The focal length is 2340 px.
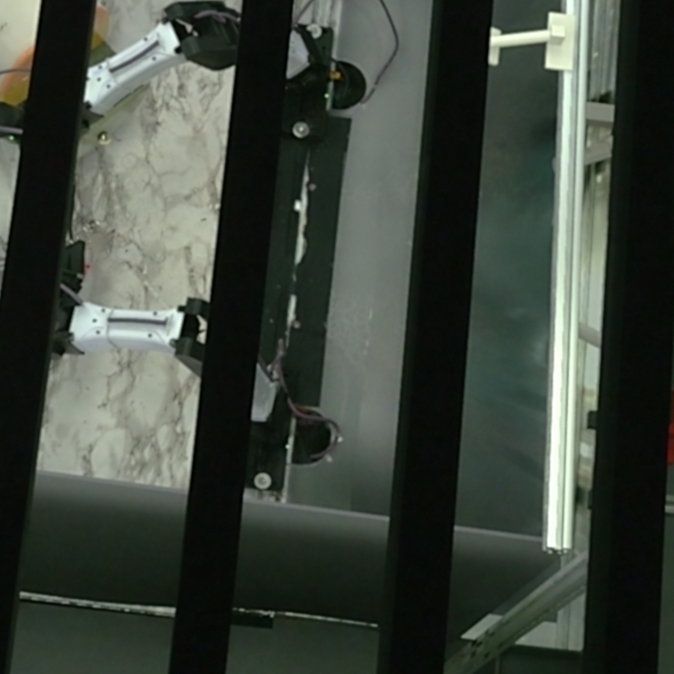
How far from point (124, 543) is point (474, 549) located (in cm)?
52.4

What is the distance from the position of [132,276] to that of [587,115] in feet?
2.669

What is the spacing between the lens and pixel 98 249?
3.730m

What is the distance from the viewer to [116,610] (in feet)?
12.205

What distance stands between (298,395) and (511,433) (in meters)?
0.352

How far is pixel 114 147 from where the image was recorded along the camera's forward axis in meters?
3.870

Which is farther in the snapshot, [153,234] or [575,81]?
[153,234]

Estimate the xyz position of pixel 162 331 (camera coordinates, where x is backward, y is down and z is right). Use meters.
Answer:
(-3.334, -0.008, -0.249)

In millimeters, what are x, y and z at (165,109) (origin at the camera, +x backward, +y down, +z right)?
(-3899, -379, -286)

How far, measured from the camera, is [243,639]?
4432 millimetres

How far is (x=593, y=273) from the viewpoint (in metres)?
3.892

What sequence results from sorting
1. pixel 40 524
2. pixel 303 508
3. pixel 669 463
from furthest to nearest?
1. pixel 669 463
2. pixel 40 524
3. pixel 303 508

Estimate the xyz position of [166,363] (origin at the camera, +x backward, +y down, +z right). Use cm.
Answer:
(-376.9, 4.3, -27.5)

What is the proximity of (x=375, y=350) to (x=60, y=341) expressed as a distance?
0.624 metres

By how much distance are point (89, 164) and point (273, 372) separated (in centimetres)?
47.0

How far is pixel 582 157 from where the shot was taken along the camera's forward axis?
2865 mm

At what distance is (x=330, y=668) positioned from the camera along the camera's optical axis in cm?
443.3

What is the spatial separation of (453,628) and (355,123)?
884mm

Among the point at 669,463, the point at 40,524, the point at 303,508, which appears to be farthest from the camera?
the point at 669,463

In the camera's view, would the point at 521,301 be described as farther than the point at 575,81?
Yes

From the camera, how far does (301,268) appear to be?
3.839m

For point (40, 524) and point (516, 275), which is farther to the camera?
point (516, 275)

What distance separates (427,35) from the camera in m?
3.987
